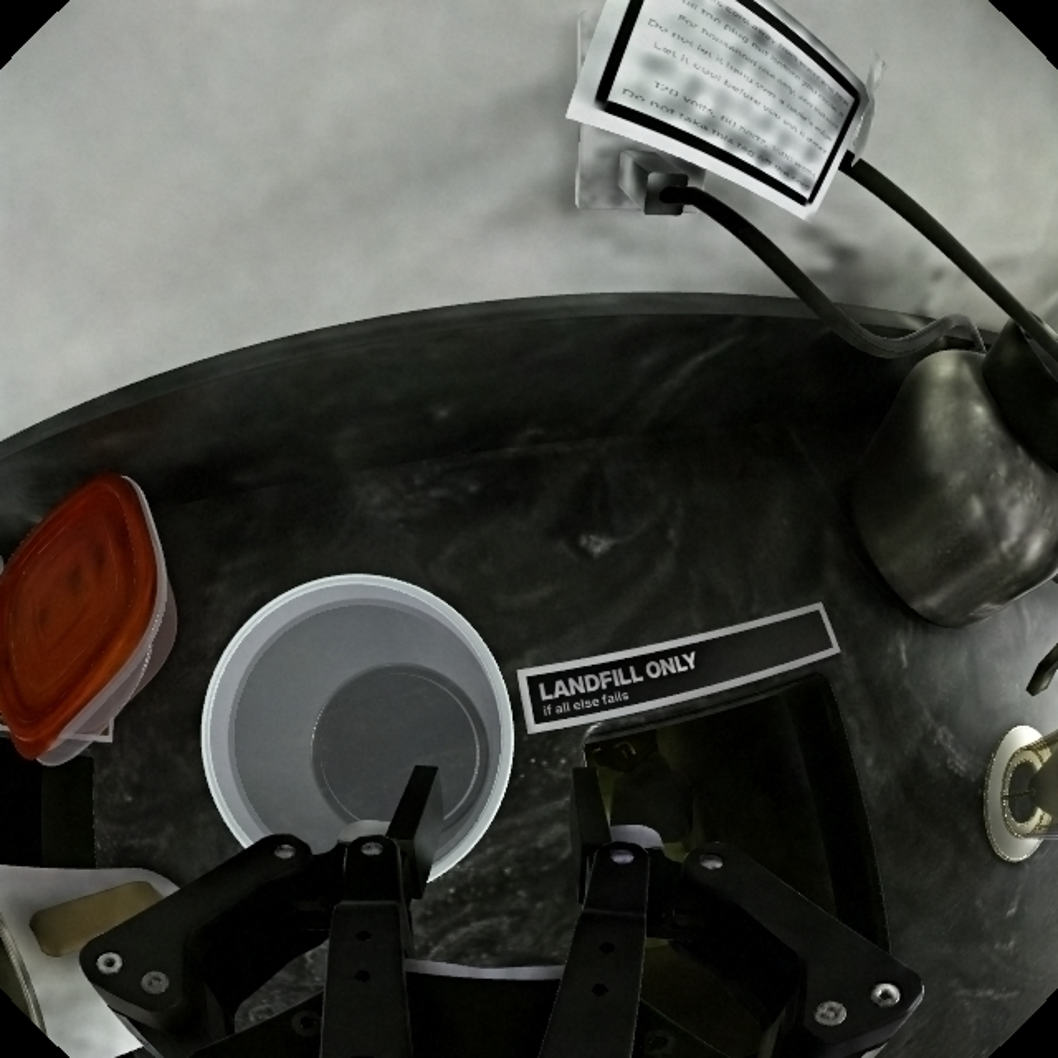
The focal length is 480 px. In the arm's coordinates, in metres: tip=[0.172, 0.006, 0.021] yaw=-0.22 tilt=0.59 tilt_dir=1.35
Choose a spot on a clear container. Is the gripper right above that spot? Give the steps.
Clear container: pixel (65, 741)
Where the gripper would land: (513, 795)
Error right in the image ≈ -0.237 m
Error up in the image ≈ -0.015 m (measured in the arm's xy plane; from this camera angle, the point appears above the landing spot)
Image right, in the arm's axes = (cos(yaw), sin(yaw)) = (cos(-0.22), sin(-0.22)) = (0.976, -0.218)
Image up, in the arm's axes = (-sin(yaw), cos(yaw)) = (0.218, 0.976)
Move = error right × image right + error up × image up = -0.237 × (0.976, -0.218) + (-0.015) × (0.218, 0.976) = (-0.235, 0.037) m
Target = tip + move = (0.172, 0.006) + (-0.235, 0.037) = (-0.063, 0.043) m
Length of the move = √((-0.235)² + 0.037²) = 0.238 m
Lined up (within 0.02 m)? 0.238 ≥ 0.02, so no
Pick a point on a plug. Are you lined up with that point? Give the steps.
Plug: pixel (653, 174)
Where the gripper would land: (513, 795)
Error right in the image ≈ 0.055 m
Error up in the image ≈ 0.192 m
Image right, in the arm's axes = (cos(yaw), sin(yaw)) = (cos(-0.22), sin(-0.22)) = (0.976, -0.218)
Image up, in the arm's axes = (-sin(yaw), cos(yaw)) = (0.218, 0.976)
Move = error right × image right + error up × image up = 0.055 × (0.976, -0.218) + 0.192 × (0.218, 0.976) = (0.096, 0.175) m
Target = tip + move = (0.172, 0.006) + (0.096, 0.175) = (0.268, 0.181) m
Length of the move = √(0.096² + 0.175²) = 0.200 m
Lined up (within 0.02 m)? 0.200 ≥ 0.02, so no
